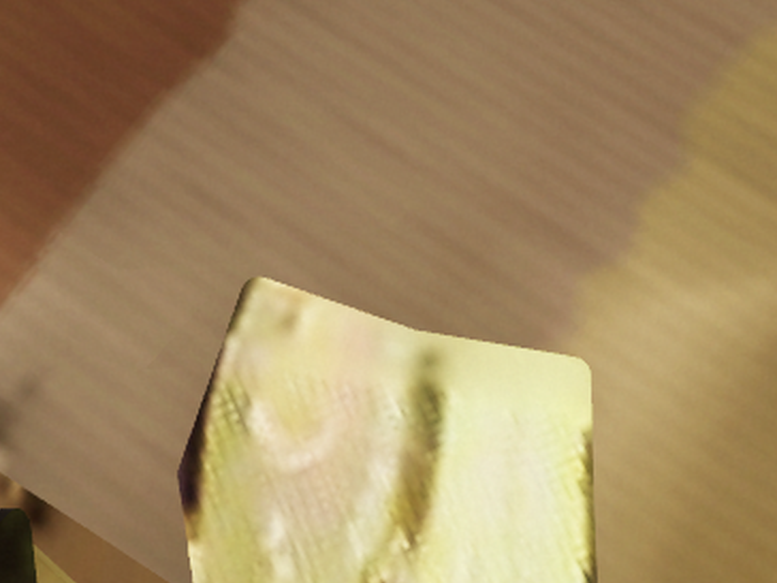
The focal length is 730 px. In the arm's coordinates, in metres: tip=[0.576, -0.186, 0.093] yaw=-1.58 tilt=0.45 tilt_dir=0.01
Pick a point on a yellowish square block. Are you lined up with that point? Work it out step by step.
Yellowish square block: at (434, 500)
Where the gripper would land: (388, 551)
Gap right in the image ≈ 0.008 m
Gap up in the image ≈ 0.008 m
Image right, in the arm's axes = (cos(yaw), sin(yaw)) = (cos(-1.58), sin(-1.58)) = (-0.009, -1.000)
Image up, in the arm's axes = (-sin(yaw), cos(yaw)) = (1.000, -0.009)
Move = gap right × image right + gap up × image up = 0.008 × (-0.009, -1.000) + 0.008 × (1.000, -0.009) = (0.008, -0.008) m
New position = tip + move = (0.576, -0.186) + (0.008, -0.008) = (0.584, -0.194) m
Distance to move = √(0.008² + (-0.008)²) = 0.011 m
Lined up (within 0.02 m)? 0.011 < 0.02, so yes
